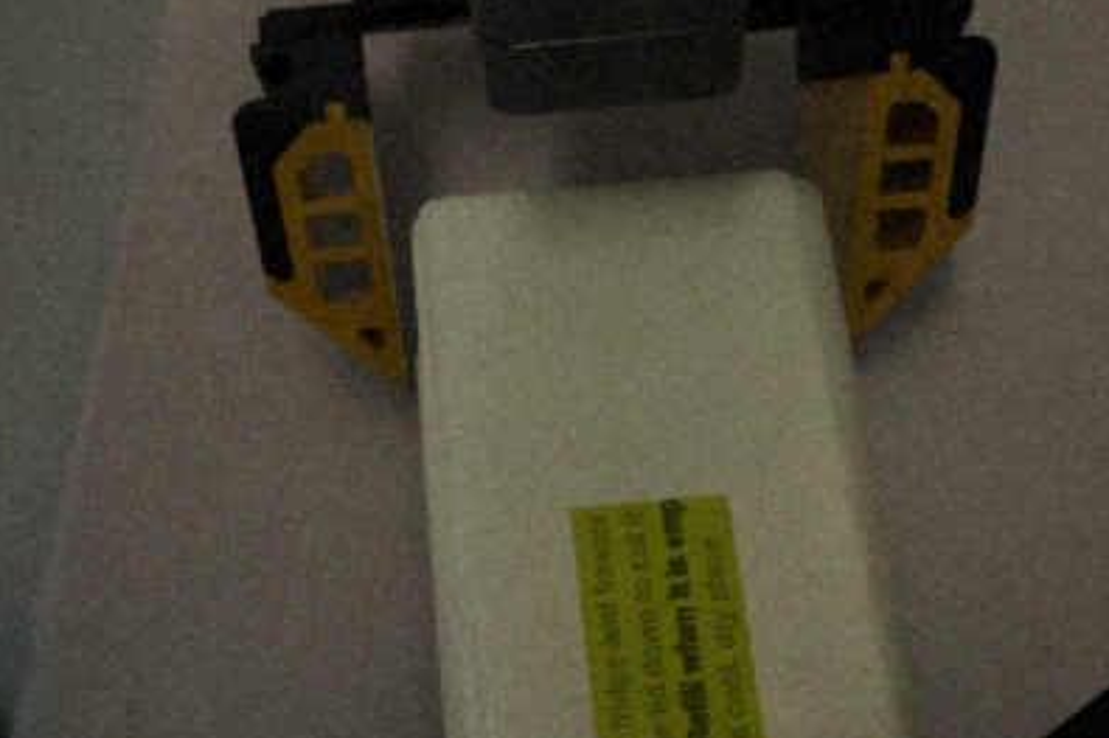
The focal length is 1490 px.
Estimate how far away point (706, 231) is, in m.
0.28
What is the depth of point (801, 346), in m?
0.27
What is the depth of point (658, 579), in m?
0.26
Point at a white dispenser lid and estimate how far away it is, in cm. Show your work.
Location: (722, 503)
Edges: (441, 589), (884, 529)
Span in pixels = sqrt((884 - 441)**2 + (589 - 529)**2) = 447 px
Physical span ~ 8.1 cm
Distance from the camera = focal length * physical span / span in pixels = 1490 * 8.1 / 447 = 27.0 cm
